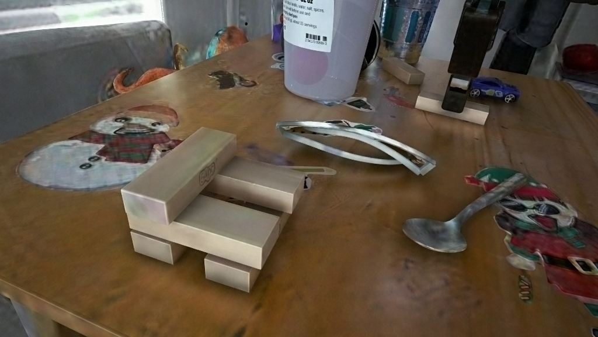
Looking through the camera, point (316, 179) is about 0.271 m away.
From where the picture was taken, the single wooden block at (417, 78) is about 0.479 m away.
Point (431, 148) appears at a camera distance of 0.330 m.
